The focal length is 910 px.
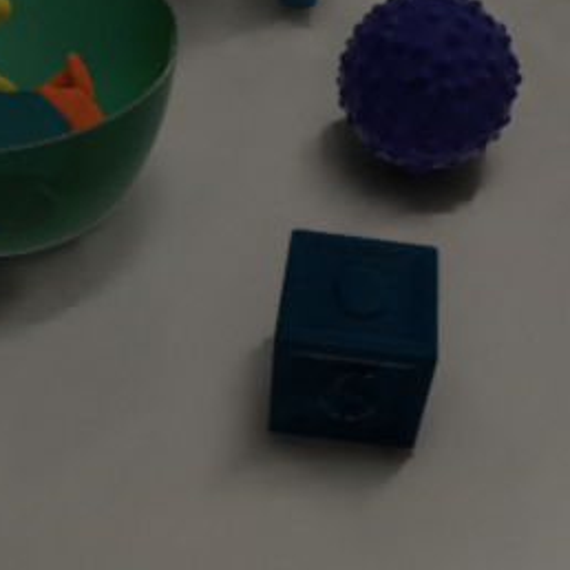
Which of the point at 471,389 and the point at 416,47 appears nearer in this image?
the point at 471,389

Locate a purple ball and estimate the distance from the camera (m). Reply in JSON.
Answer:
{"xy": [418, 74], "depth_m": 0.384}

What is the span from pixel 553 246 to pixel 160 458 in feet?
0.671

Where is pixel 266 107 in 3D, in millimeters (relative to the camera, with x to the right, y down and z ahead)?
(-9, -93, 472)

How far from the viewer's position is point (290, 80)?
1.608 ft

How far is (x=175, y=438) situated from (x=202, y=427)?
0.010 meters

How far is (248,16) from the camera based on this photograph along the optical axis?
1.745 feet

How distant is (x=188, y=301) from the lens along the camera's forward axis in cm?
37.8

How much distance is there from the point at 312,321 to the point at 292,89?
0.213m

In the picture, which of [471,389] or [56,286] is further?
[56,286]

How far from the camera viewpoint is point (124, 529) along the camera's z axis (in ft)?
1.012

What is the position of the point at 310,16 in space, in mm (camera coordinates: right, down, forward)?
(15, -160, 537)

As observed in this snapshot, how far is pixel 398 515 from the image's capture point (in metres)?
0.316

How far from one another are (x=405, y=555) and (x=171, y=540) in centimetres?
7.8

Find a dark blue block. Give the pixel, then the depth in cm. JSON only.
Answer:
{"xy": [343, 372], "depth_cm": 30.6}

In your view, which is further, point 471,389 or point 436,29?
point 436,29

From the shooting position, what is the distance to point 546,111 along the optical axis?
487mm

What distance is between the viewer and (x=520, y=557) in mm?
307

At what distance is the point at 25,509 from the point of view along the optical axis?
1.023 feet
